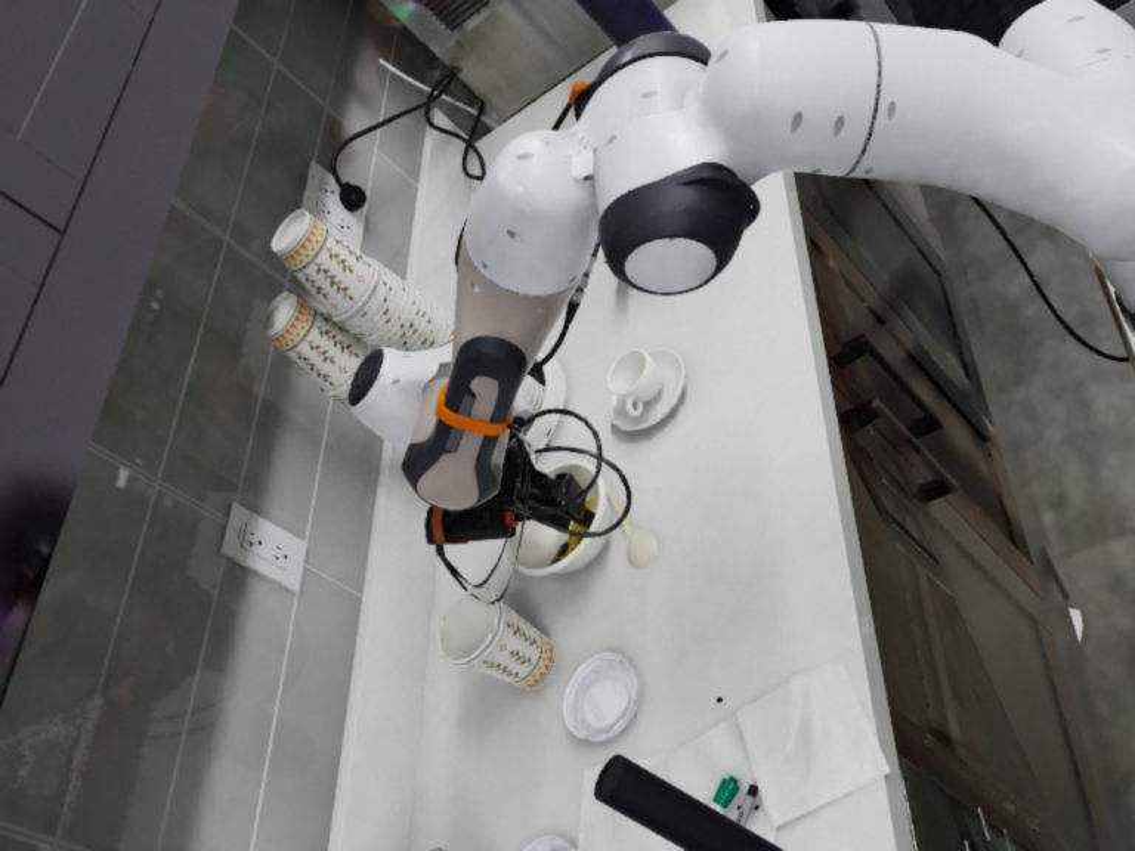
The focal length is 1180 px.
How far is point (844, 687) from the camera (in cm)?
110.2
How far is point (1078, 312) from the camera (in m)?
2.183
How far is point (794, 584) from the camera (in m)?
1.203
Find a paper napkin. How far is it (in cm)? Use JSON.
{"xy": [809, 730], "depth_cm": 109.7}
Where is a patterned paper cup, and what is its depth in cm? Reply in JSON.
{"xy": [503, 656], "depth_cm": 130.4}
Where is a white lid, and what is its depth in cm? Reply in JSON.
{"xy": [606, 693], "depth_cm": 128.4}
